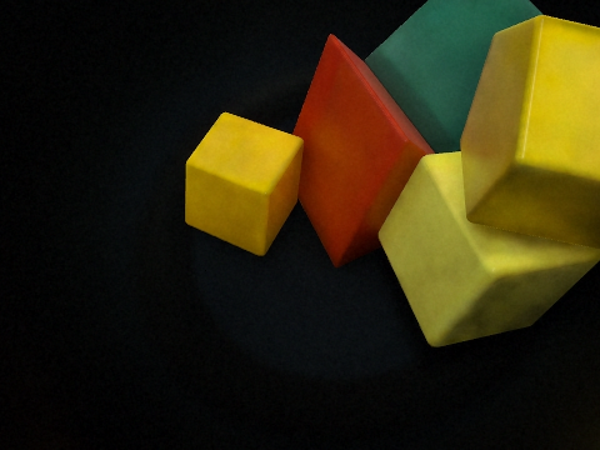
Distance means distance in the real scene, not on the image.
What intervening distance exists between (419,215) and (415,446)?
0.165 ft

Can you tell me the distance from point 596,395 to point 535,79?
0.195ft

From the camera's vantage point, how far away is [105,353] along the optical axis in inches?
5.28

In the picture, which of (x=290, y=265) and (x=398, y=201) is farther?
(x=290, y=265)

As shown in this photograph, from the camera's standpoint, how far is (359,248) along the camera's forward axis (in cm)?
14.4

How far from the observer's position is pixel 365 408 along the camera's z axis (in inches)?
5.06

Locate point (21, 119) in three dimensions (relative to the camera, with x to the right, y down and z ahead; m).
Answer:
(-0.070, -0.027, 0.144)

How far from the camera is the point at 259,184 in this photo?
14.6cm

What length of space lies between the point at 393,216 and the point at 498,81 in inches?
1.64

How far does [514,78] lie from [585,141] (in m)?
0.017

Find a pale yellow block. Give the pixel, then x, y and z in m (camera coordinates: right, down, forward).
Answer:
[423, 238], at (0.027, 0.003, 0.121)

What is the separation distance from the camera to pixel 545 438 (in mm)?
99

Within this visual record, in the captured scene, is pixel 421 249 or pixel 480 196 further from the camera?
pixel 421 249

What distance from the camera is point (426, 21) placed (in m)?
0.137

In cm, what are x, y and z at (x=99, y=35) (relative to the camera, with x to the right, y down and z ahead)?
(-5.6, -5.3, 15.8)

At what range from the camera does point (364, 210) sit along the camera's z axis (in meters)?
0.132

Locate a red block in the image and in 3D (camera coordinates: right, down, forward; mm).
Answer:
[355,124], at (13, -24, 131)

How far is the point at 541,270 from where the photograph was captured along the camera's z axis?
105mm

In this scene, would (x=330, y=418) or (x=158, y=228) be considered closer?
(x=330, y=418)
